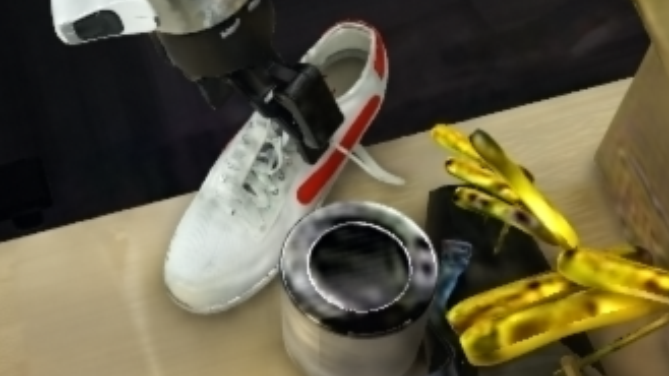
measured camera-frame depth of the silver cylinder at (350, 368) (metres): 1.005
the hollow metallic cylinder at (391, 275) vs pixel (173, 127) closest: hollow metallic cylinder at (391, 275)
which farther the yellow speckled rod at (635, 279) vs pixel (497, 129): pixel (497, 129)
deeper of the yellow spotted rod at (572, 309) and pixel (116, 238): pixel (116, 238)
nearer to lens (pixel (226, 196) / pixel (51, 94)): pixel (226, 196)
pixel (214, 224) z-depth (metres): 1.073
